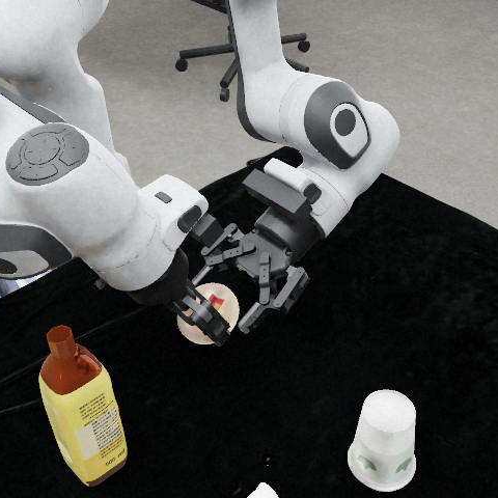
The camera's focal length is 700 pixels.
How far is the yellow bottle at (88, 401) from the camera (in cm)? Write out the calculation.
Actual size ≈ 7.0 cm
Edges: (47, 415), (114, 393)
Apparent size = √((114 − 47)² + (415 − 393)²) = 71 px
Distance = focal length × actual size ÷ apparent size = 700 × 7.0 ÷ 71 = 69.0 cm
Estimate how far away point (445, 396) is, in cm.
83.8
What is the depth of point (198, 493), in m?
0.750
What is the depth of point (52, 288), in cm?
100.7
